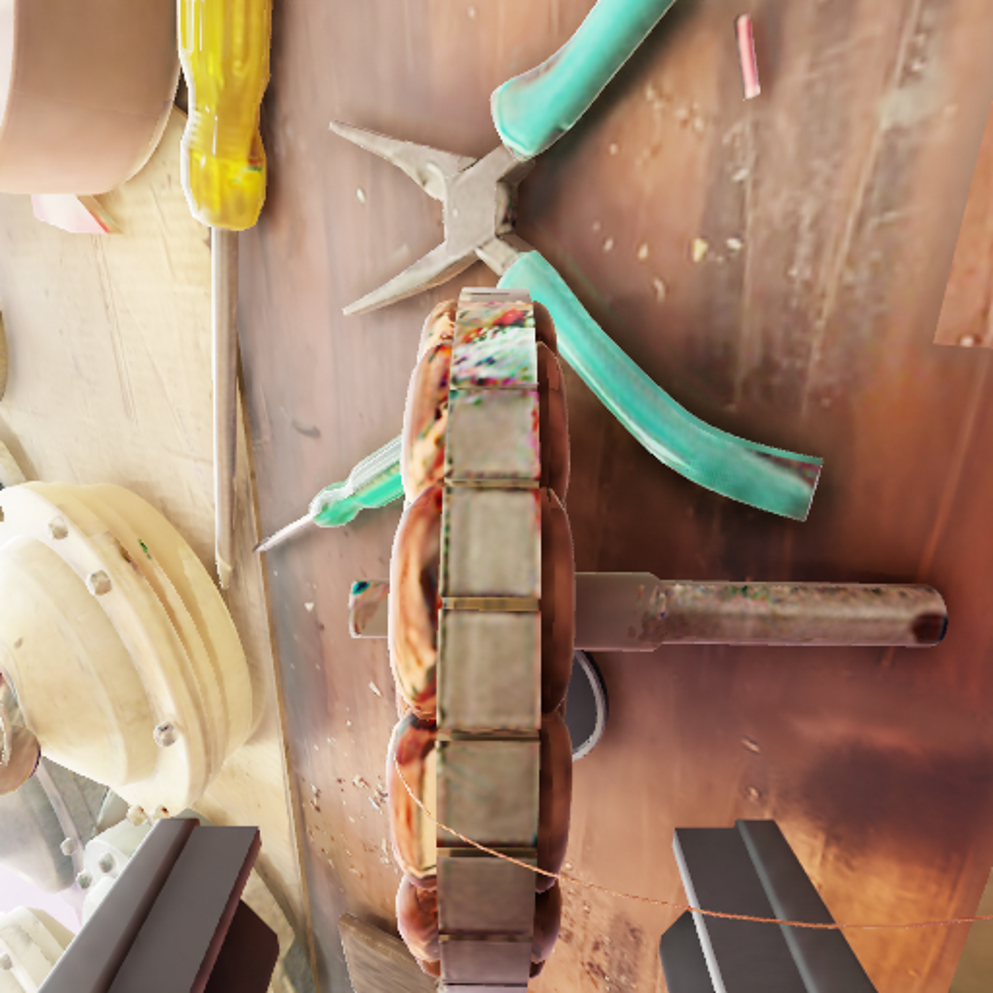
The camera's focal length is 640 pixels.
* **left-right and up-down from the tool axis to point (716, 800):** right 6.8 cm, down 7.5 cm
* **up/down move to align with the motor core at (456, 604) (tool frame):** up 3.5 cm
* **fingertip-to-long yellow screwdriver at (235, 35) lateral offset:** left 7.1 cm
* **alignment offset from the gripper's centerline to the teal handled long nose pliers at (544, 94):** right 1.4 cm, up 10.8 cm
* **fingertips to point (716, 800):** 13.3 cm
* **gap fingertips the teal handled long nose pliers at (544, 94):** 14.9 cm
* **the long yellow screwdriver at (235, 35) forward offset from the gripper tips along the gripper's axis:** 15.9 cm
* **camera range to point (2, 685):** 28.3 cm
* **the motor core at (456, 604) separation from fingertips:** 3.6 cm
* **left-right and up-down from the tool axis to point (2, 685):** left 21.3 cm, down 10.2 cm
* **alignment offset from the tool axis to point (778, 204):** right 6.3 cm, up 8.4 cm
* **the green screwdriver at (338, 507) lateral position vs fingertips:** left 5.3 cm
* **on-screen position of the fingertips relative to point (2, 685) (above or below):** below
